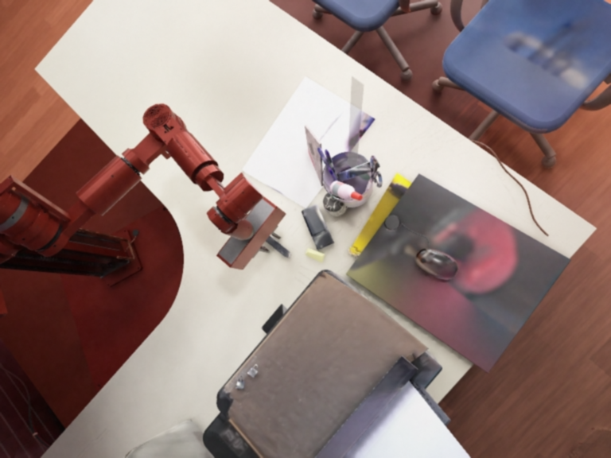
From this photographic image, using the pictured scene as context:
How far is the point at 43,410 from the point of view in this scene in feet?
6.29

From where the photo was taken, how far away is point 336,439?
2.575ft

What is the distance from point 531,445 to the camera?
1.50 metres

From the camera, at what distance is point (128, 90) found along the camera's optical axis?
1250mm

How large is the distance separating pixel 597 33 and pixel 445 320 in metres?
1.04

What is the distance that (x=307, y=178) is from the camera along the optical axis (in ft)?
3.51

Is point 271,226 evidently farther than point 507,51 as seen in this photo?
No

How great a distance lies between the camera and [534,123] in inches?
49.38

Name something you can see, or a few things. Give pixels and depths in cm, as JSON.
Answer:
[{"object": "printer", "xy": [430, 367], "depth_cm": 78.4}, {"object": "blue chair", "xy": [362, 22], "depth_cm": 144.4}]

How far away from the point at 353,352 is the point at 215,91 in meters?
0.81

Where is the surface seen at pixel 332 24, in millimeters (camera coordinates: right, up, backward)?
(127, 977, -1972)

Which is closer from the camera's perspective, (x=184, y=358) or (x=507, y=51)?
(x=184, y=358)

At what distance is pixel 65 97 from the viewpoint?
130.0 centimetres

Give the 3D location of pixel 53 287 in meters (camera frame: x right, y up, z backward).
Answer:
(-1.259, -0.292, -2.068)

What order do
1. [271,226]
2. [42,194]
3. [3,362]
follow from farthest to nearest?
[42,194] → [3,362] → [271,226]

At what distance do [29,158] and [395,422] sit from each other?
234.8 centimetres

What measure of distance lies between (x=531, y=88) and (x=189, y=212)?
1.09 metres

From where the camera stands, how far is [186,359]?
1.06m
